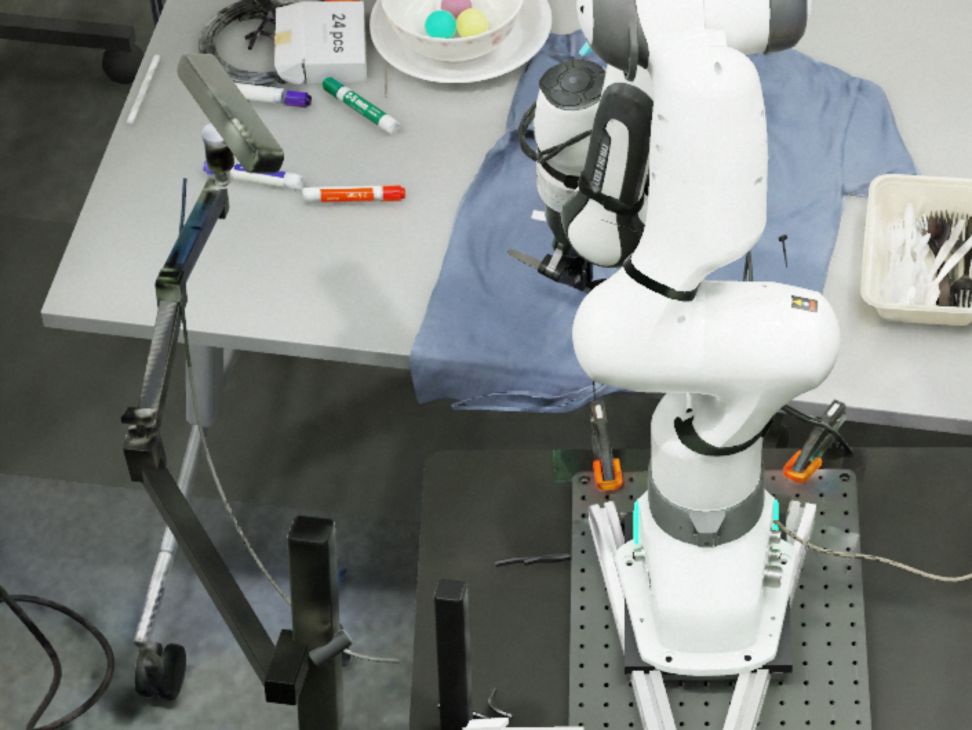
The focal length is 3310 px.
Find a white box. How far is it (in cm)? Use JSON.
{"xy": [310, 37], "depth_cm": 409.1}
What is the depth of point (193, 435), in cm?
445.4
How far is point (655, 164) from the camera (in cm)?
307.7
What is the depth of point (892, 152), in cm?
399.4
